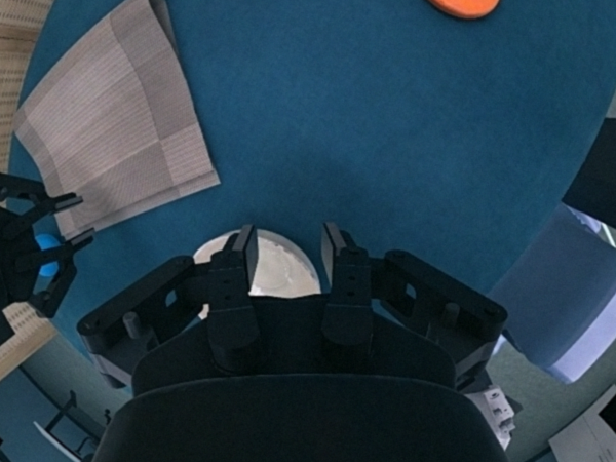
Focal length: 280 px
What is the lateral distance, with direction, from the gripper tips to the checked placemat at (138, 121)? 157 mm left, approximately.
How much space is there between your fingertips and the surface at (295, 52)? The surface at (295, 52) is 163 mm away.
left/right + up/down from the tool axis to the surface at (543, 202) It needs 261 mm right and 2 mm up.
From the camera, how far is the checked placemat? The camera is 247 mm from the checked placemat.
how far do the fingers have to go forward to get to the surface at (543, 202) 54 mm from the fingertips.
